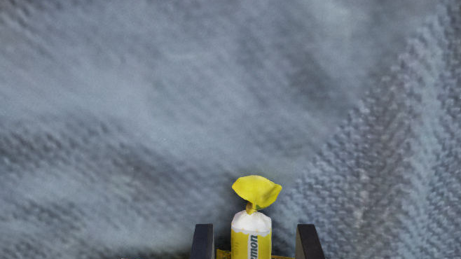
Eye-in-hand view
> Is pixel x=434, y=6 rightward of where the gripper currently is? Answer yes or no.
Yes
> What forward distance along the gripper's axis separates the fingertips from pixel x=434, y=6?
Around 0.3 inches forward.
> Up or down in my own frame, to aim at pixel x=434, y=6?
Up in the wrist-cam view.
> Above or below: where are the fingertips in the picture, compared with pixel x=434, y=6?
The fingertips appear below pixel x=434, y=6 in the picture.
